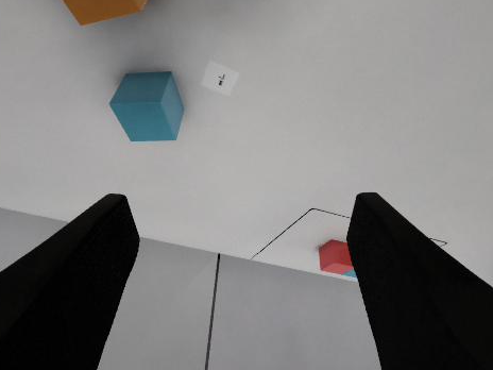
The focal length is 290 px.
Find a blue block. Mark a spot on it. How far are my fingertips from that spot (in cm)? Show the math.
Where the fingertips would meet: at (242, 219), depth ≈ 9.7 cm
Blue block: at (142, 117), depth ≈ 22.7 cm
Forward = object depth − fingertip depth = 22.7 − 9.7 = 13.0 cm
Right of the fingertips ≈ -8.3 cm
Down from the fingertips ≈ -6.1 cm
Total distance = √(forward² + right² + down²) = √(13.0² + (-8.3)² + (-6.1)²) = 16.6 cm
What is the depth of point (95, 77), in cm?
24.7
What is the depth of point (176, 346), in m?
0.433
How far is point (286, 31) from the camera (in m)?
0.209
